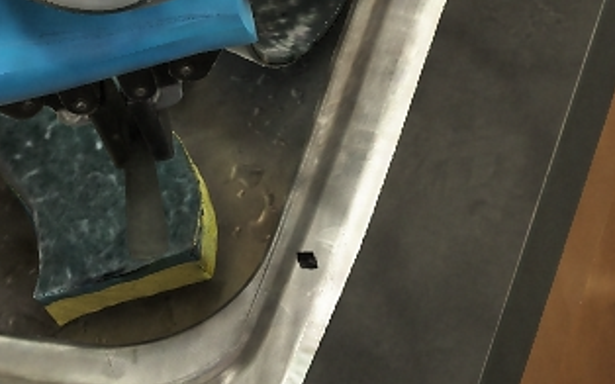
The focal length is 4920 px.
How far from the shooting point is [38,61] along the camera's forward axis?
5.049ft

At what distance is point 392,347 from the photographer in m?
1.69

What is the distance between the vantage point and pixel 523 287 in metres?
1.71

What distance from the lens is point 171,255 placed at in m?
1.85

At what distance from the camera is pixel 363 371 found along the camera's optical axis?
66.32 inches

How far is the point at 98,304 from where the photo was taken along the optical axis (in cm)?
187.3

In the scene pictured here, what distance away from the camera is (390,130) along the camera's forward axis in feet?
5.70

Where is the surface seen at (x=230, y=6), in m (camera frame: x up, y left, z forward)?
(0.058, 0.024, 1.528)

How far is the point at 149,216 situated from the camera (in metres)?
1.71

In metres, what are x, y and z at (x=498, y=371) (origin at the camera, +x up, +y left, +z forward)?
(-0.061, -0.065, 1.689)

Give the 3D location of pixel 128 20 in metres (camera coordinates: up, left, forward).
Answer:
(0.054, 0.056, 1.535)

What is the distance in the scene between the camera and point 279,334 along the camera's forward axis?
66.71 inches
